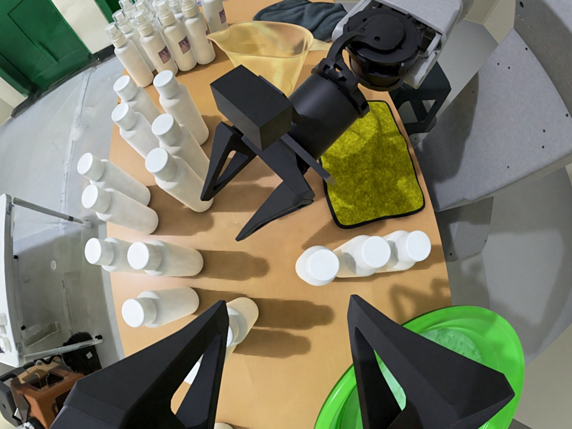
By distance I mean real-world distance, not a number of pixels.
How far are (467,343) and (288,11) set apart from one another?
26.16 inches

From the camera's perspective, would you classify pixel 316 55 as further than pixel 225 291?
Yes

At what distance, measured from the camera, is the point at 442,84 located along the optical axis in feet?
2.427

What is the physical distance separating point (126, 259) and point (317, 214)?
0.241m

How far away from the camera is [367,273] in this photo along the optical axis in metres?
0.212

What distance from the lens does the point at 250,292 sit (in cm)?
30.9

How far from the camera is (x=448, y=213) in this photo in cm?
69.7

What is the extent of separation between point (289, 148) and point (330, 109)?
44mm

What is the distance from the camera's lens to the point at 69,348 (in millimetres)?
722

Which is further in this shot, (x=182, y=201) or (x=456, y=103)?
(x=456, y=103)

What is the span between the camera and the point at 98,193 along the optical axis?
0.204 meters

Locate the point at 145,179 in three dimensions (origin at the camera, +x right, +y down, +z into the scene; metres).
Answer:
(-0.218, -0.053, 0.345)

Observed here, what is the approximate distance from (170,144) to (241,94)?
15.0cm

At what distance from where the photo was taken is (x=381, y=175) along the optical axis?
318 mm

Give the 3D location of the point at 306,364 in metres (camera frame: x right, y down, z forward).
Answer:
(0.027, 0.195, 0.287)

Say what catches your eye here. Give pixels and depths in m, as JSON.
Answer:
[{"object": "white spray bottle", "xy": [126, 48], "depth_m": 0.289}]

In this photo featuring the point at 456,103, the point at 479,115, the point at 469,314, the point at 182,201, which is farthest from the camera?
the point at 456,103

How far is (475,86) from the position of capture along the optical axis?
28.9 cm
